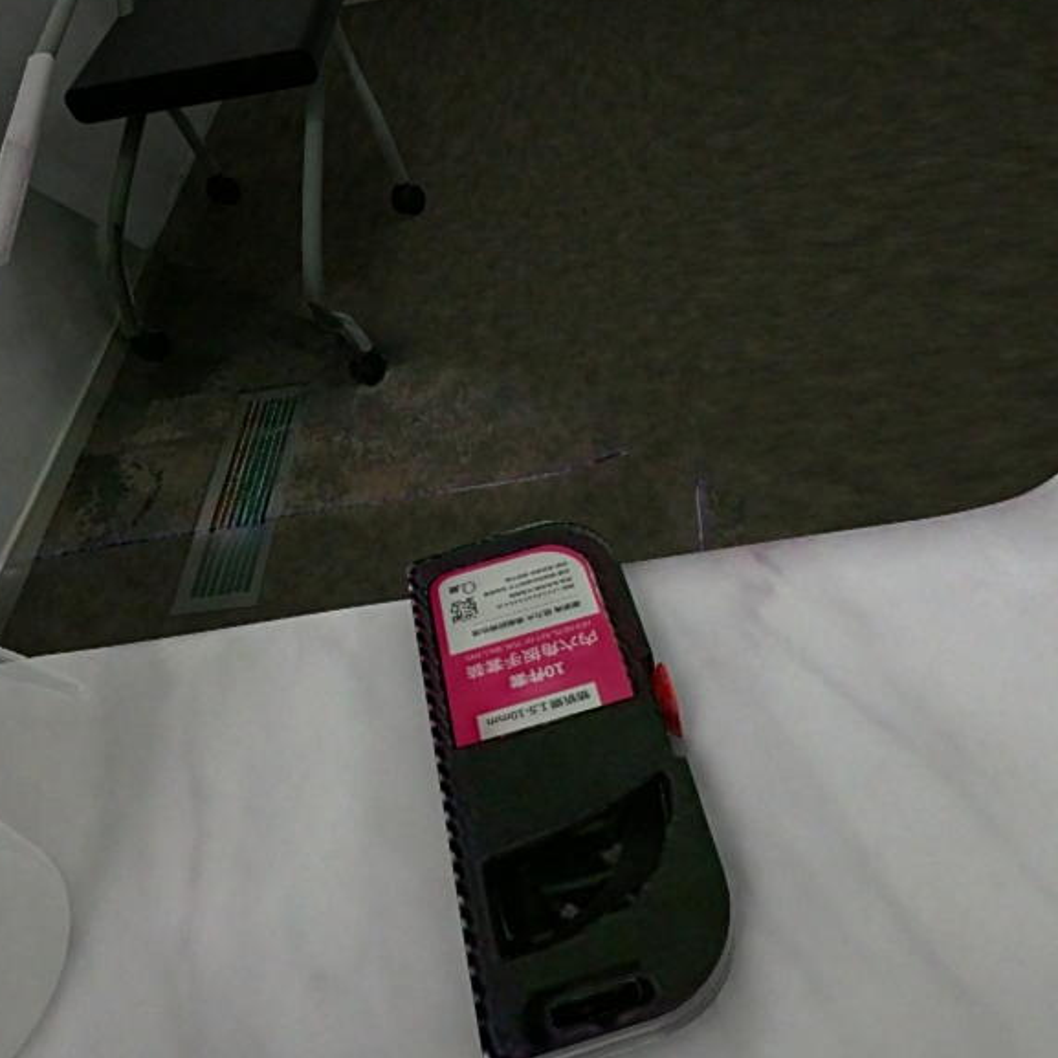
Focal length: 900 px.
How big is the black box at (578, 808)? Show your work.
Physical size ≈ 21.7 cm
Endpoints: (531, 524), (619, 1052)
Size in the image = √((619 − 531)² + (1052 − 524)²) = 535 px
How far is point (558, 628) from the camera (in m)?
0.382
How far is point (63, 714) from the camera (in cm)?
43.9
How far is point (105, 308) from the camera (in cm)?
182.3
